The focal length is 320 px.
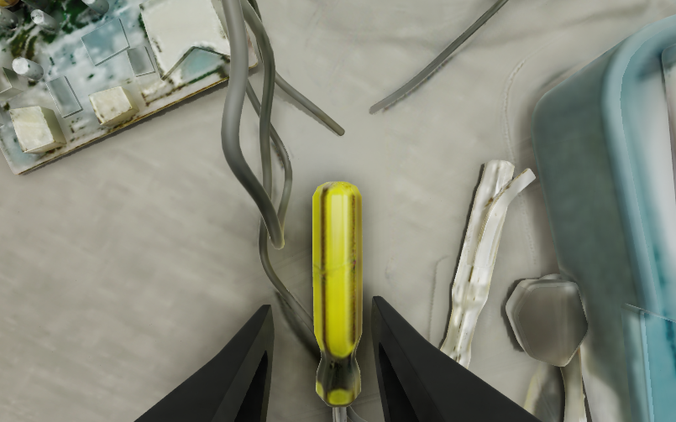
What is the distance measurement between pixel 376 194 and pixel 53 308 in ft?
0.480

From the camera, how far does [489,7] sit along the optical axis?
13.7 cm

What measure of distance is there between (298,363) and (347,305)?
0.140ft

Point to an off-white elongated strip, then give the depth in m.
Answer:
(498, 188), 0.130 m

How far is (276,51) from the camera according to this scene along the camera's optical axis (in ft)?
0.436

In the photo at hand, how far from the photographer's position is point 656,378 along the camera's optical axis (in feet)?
0.328

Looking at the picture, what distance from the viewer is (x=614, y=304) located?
0.113 meters

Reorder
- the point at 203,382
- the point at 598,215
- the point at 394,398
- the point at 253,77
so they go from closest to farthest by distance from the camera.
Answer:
the point at 203,382 < the point at 394,398 < the point at 598,215 < the point at 253,77

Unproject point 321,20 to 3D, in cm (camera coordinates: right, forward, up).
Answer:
(-0.7, 13.3, 7.7)

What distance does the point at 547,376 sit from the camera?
0.145 meters

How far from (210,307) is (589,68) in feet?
0.542

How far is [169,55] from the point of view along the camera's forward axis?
0.404 feet

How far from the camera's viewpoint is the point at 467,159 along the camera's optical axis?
0.139 meters

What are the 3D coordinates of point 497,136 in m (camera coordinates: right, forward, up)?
(0.067, 0.139, 0.031)

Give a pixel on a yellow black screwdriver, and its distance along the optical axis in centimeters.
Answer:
(329, 263), 11.8 centimeters

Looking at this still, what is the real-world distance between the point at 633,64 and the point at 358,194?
0.090 m

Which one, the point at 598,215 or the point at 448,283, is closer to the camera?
the point at 598,215

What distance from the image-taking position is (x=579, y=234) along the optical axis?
12.2cm

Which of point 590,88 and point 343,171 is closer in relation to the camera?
point 590,88
